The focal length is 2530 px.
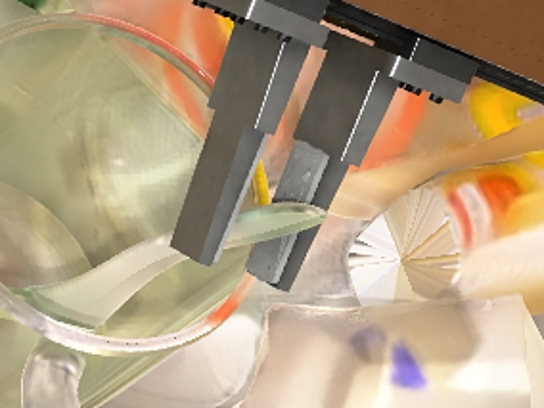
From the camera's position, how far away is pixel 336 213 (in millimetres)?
902

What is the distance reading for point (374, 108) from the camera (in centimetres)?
69.9

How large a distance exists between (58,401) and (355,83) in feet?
0.41

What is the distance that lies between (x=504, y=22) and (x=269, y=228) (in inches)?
3.43

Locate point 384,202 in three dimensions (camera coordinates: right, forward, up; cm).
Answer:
(3.9, 89.5, 0.1)

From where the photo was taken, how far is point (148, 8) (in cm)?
85.6

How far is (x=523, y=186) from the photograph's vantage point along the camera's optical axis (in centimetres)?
88.1

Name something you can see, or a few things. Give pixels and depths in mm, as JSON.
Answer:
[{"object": "packaging", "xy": [456, 225], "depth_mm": 868}]

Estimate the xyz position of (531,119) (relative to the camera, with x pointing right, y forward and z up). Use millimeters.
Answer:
(89, 871, 29)

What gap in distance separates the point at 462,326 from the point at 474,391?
24 millimetres

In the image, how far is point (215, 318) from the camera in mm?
746

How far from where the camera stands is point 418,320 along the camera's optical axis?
0.87m

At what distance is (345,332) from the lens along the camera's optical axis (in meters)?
0.85

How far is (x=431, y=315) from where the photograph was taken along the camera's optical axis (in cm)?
86.9

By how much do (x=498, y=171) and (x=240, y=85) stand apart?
21.1cm
